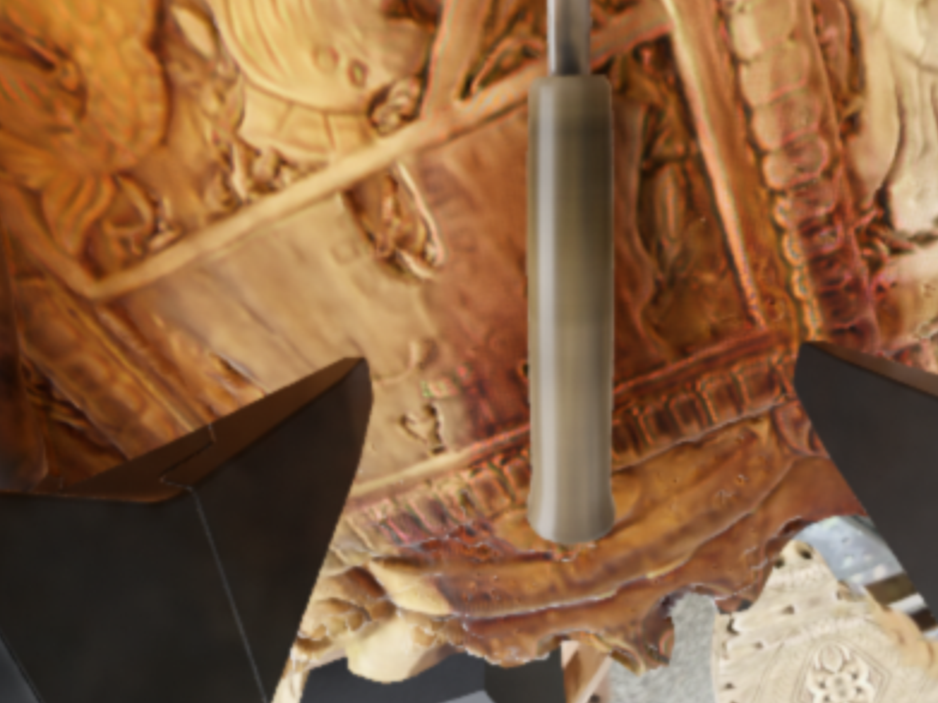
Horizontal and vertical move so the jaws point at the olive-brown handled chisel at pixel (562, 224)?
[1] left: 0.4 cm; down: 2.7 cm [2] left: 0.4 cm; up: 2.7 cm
[2]
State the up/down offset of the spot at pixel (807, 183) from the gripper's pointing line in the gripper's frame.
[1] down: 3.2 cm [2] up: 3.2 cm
[2]
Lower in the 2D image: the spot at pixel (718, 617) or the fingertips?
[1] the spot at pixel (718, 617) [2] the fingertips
[1]
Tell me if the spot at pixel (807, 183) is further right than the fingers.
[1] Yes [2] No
[1]
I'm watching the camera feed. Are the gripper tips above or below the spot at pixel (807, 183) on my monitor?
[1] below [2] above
[1]
